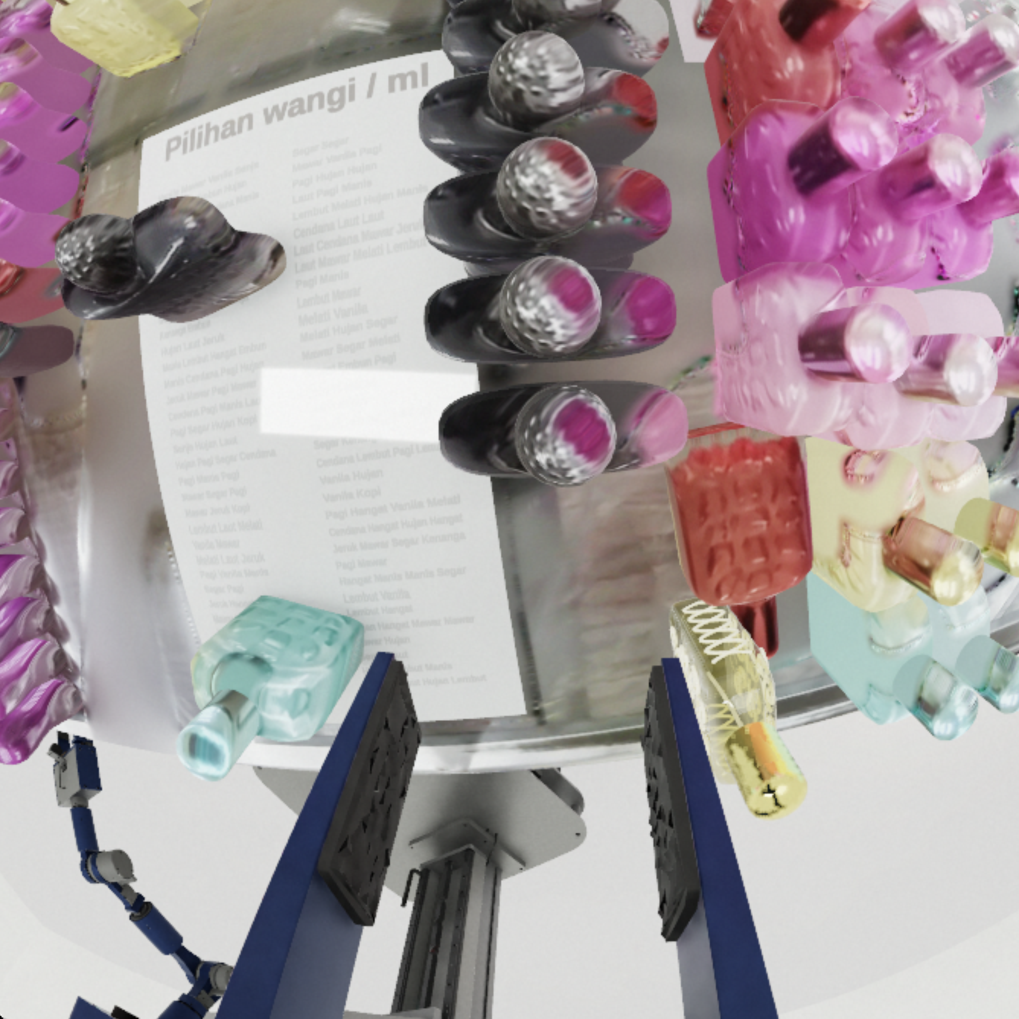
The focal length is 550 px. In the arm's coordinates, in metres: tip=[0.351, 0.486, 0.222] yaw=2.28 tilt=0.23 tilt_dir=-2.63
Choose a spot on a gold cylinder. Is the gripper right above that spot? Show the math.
Gold cylinder: at (750, 759)
Where the gripper would land: (538, 533)
Gap right in the image: about 0.071 m
Gap up in the image: about -0.054 m
Image right, in the arm's axes = (cos(yaw), sin(yaw)) = (cos(2.28), sin(2.28)) = (-0.651, 0.759)
Image up, in the arm's axes = (-sin(yaw), cos(yaw)) = (-0.759, -0.651)
Move = gap right * image right + gap up * image up = 0.071 * (-0.651, 0.759) + (-0.054) * (-0.759, -0.651) = (-0.005, 0.089) m
Goal = tip + move = (0.351, 0.486) + (-0.005, 0.089) = (0.346, 0.575) m
Distance to move = sqrt((-0.005)^2 + 0.089^2) = 0.089 m
Lined up (within 0.02 m)? 0.089 >= 0.02, so no
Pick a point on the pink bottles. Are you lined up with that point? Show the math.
Pink bottles: at (803, 357)
Where the gripper would land: (538, 533)
Gap right in the image: about 0.081 m
Gap up in the image: about 0.076 m
Image right, in the arm's axes = (cos(yaw), sin(yaw)) = (cos(2.28), sin(2.28)) = (-0.651, 0.759)
Image up, in the arm's axes = (-sin(yaw), cos(yaw)) = (-0.759, -0.651)
Move = gap right * image right + gap up * image up = 0.081 * (-0.651, 0.759) + 0.076 * (-0.759, -0.651) = (-0.110, 0.012) m
Goal = tip + move = (0.351, 0.486) + (-0.110, 0.012) = (0.241, 0.498) m
Distance to move = sqrt((-0.110)^2 + 0.012^2) = 0.111 m
Lined up (within 0.02 m)? 0.111 >= 0.02, so no
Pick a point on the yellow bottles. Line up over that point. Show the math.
Yellow bottles: at (890, 546)
Where the gripper would land: (538, 533)
Gap right in the image: about 0.119 m
Gap up in the image: about 0.015 m, ignoring height (the point only appears below the landing spot because of the viewpoint)
Image right, in the arm's axes = (cos(yaw), sin(yaw)) = (cos(2.28), sin(2.28)) = (-0.651, 0.759)
Image up, in the arm's axes = (-sin(yaw), cos(yaw)) = (-0.759, -0.651)
Move = gap right * image right + gap up * image up = 0.119 * (-0.651, 0.759) + 0.015 * (-0.759, -0.651) = (-0.089, 0.081) m
Goal = tip + move = (0.351, 0.486) + (-0.089, 0.081) = (0.262, 0.567) m
Distance to move = sqrt((-0.089)^2 + 0.081^2) = 0.120 m
Lined up to begin with (within 0.02 m)? 0.120 >= 0.02, so no
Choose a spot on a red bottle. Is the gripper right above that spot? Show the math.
Red bottle: at (773, 35)
Where the gripper would land: (538, 533)
Gap right in the image: about 0.082 m
Gap up in the image: about 0.192 m
Image right, in the arm's axes = (cos(yaw), sin(yaw)) = (cos(2.28), sin(2.28)) = (-0.651, 0.759)
Image up, in the arm's axes = (-sin(yaw), cos(yaw)) = (-0.759, -0.651)
Move = gap right * image right + gap up * image up = 0.082 * (-0.651, 0.759) + 0.192 * (-0.759, -0.651) = (-0.199, -0.063) m
Goal = tip + move = (0.351, 0.486) + (-0.199, -0.063) = (0.152, 0.423) m
Distance to move = sqrt((-0.199)^2 + (-0.063)^2) = 0.209 m
Lined up (within 0.02 m)? 0.209 >= 0.02, so no
